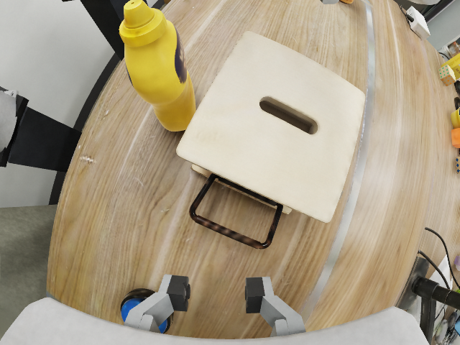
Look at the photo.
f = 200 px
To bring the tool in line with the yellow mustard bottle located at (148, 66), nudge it left.
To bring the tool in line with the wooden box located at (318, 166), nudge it right.
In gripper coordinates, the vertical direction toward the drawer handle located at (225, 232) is down.
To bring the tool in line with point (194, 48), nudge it left.
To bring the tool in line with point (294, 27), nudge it right.
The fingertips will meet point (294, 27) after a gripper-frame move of 139 mm right, 285 mm up and 307 mm forward.
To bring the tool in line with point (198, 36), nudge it left.
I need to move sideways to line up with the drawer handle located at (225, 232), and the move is 3 mm right.
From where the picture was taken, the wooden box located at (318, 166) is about 166 mm away.
